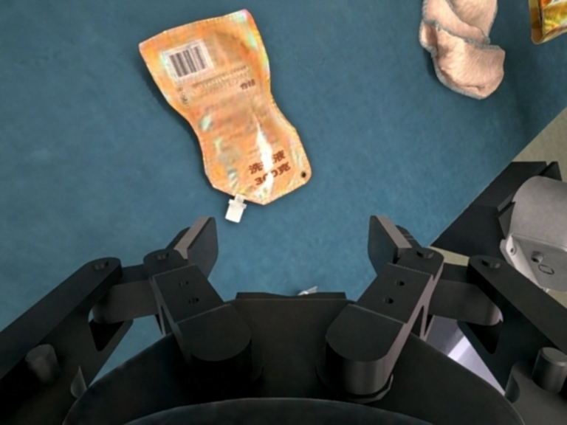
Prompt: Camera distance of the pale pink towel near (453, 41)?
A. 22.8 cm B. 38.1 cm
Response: B.

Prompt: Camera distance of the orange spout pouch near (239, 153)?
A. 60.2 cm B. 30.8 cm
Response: B.

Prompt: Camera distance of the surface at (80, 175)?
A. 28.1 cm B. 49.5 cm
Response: A.

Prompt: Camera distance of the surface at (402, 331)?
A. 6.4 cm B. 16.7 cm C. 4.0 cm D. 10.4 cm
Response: A.

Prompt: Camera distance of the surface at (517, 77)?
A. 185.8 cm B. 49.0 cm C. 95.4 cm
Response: B.

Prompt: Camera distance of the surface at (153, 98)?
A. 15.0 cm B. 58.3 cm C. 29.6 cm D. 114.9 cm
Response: C.

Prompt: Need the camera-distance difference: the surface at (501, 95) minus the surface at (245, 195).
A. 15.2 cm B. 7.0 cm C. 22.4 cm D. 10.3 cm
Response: A.

